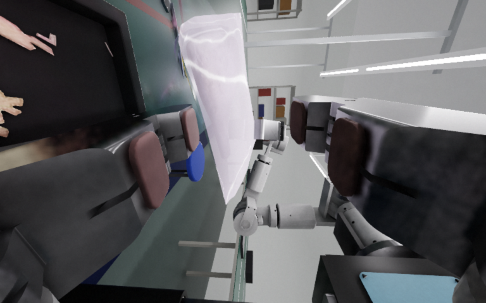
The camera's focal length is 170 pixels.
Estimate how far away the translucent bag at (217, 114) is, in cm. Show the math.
Actual size ≈ 19.4 cm
Endpoints: (205, 15), (228, 201)
Size in the image = √((228 − 205)² + (201 − 15)²) = 187 px
Distance from the camera = focal length × actual size / size in the image = 170 × 19.4 / 187 = 17.6 cm
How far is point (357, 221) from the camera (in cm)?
47.9
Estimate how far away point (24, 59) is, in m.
0.112
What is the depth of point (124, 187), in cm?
5.3
